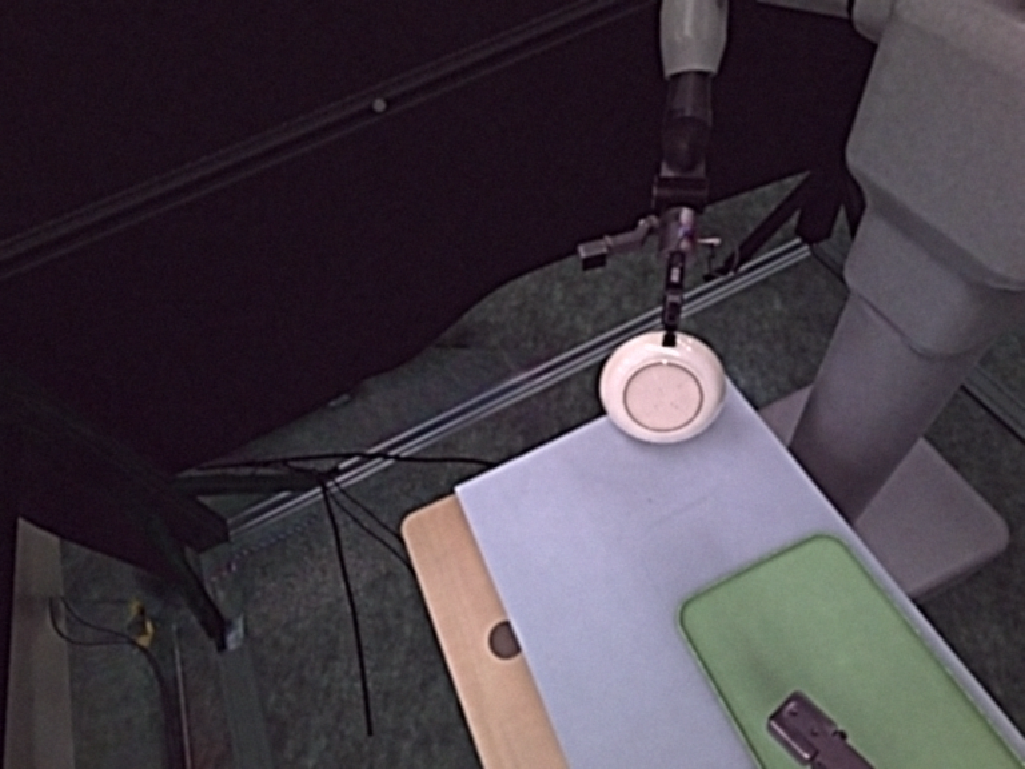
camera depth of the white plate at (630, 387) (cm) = 89.9
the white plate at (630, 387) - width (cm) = 17.5
